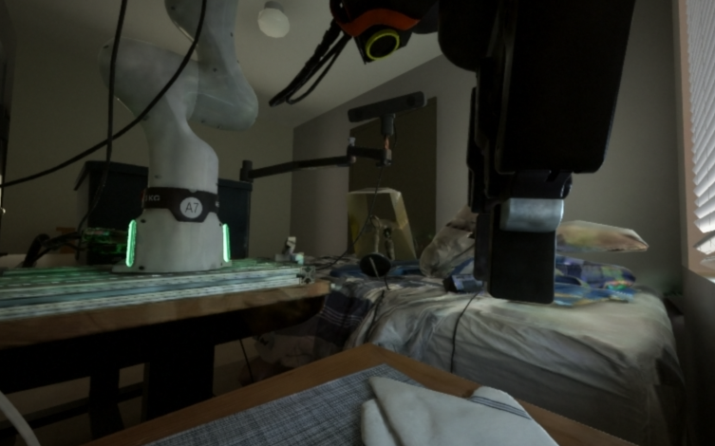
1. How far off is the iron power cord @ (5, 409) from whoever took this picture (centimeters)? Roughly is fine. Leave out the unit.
22
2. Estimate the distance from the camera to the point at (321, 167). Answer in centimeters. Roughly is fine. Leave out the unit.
75
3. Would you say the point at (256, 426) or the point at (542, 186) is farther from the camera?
point at (256, 426)
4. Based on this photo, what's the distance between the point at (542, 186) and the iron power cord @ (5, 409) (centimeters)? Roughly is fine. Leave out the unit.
40
